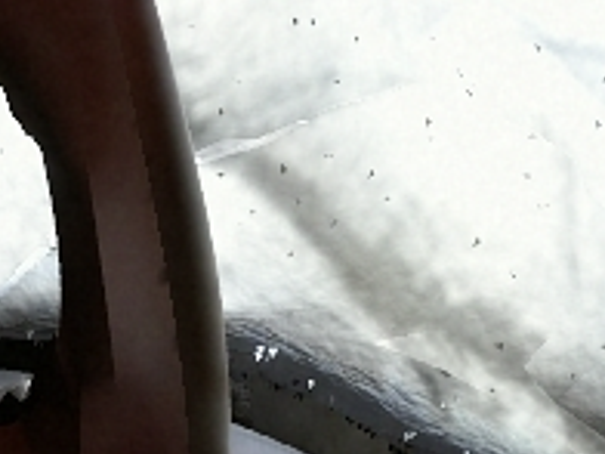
The camera is separated from the surface at (192, 322) by 6.3 centimetres.
The distance from the surface at (384, 378) to the surface at (192, 322) is 13.9 centimetres.
Along the camera's viewing axis, the surface at (575, 10) is 20.3 centimetres out.
